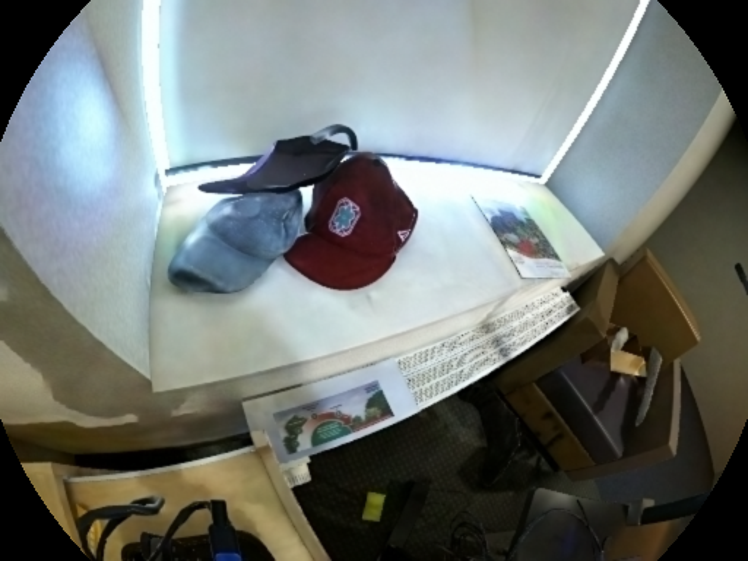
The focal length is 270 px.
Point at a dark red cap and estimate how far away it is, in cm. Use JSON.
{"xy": [357, 246], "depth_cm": 41.8}
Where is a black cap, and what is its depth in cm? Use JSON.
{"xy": [317, 159], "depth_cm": 46.7}
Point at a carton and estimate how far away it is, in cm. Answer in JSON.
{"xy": [617, 341], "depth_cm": 74.9}
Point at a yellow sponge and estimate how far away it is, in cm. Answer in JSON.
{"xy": [373, 500], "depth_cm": 78.4}
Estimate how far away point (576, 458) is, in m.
0.807
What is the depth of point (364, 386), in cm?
48.2
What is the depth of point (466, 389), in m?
1.146
